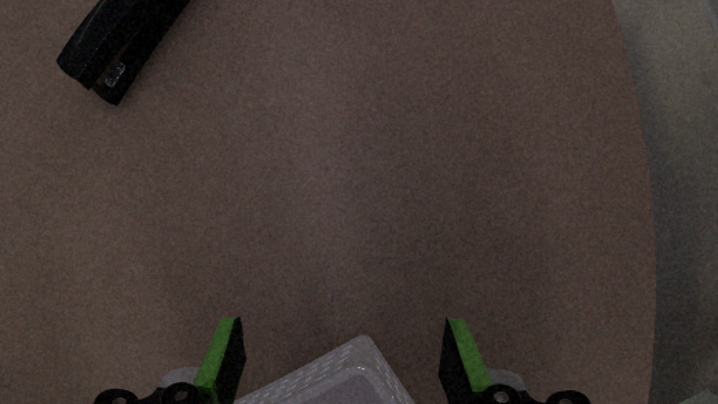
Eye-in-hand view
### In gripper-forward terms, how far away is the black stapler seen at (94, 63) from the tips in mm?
104 millimeters

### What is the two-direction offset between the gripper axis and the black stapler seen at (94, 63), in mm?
left by 154 millimeters, then up by 102 millimeters

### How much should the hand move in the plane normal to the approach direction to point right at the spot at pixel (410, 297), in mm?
right by 44 millimeters, then down by 46 millimeters

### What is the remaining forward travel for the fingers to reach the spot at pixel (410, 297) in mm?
92 millimeters

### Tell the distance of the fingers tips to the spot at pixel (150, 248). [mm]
177 millimeters

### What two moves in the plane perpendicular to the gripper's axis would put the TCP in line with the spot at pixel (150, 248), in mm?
left by 133 millimeters, then down by 27 millimeters

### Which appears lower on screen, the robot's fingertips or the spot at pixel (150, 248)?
the robot's fingertips

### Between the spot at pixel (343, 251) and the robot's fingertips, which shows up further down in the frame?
the robot's fingertips

